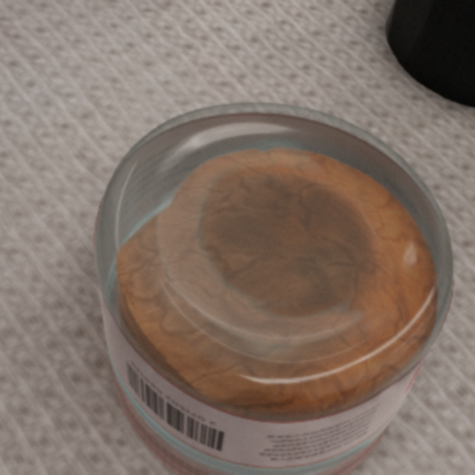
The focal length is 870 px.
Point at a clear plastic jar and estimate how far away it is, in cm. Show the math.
Position in the image: (312, 329)
Edge pixels: (98, 288), (452, 288)
Size in the image = 452 - 98 = 354 px
Real size ≈ 7.7 cm
Depth = focal length * real size / size in the image = 870 * 7.7 / 354 = 18.9 cm
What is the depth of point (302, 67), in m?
0.323
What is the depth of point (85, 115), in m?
0.296
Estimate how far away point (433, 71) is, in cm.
31.9
